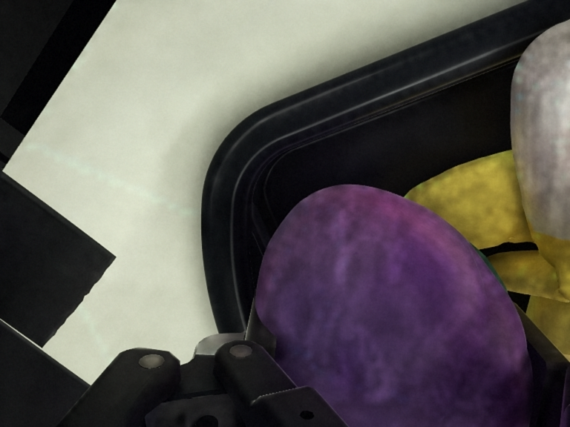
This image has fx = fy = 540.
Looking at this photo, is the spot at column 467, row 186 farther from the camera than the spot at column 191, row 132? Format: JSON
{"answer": false}
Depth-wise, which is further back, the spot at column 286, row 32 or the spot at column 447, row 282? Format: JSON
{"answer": "spot at column 286, row 32"}
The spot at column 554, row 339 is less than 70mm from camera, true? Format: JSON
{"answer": false}
